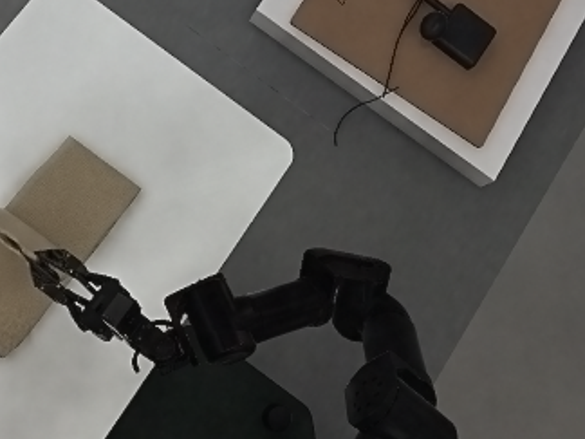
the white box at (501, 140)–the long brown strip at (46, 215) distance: 1.6 m
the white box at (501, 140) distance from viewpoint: 2.7 m
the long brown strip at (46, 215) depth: 1.6 m
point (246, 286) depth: 2.5 m
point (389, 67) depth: 2.7 m
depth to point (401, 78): 2.7 m
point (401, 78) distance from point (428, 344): 0.8 m
